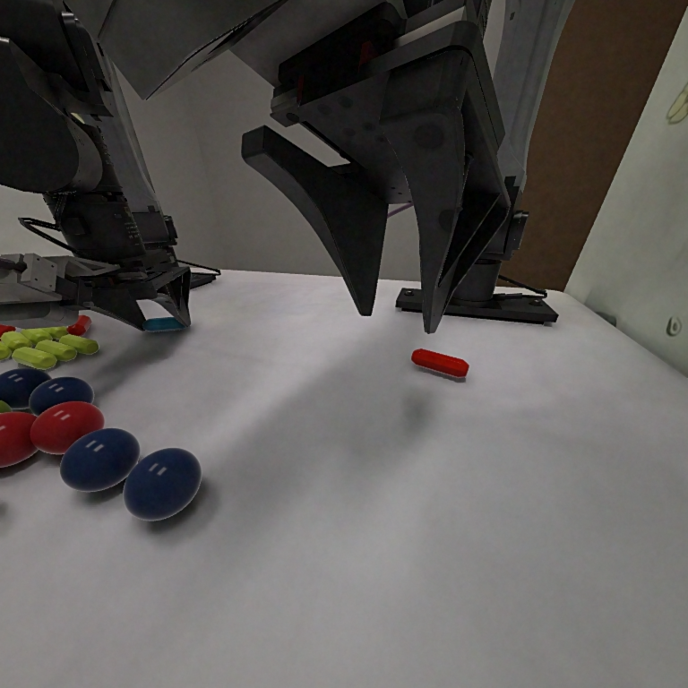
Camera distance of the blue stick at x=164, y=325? That's 334 millimetres.
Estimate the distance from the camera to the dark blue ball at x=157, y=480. That's 120 millimetres.
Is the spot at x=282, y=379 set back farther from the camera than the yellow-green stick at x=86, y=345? No
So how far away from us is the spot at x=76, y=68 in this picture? I'd estimate 190 millimetres.
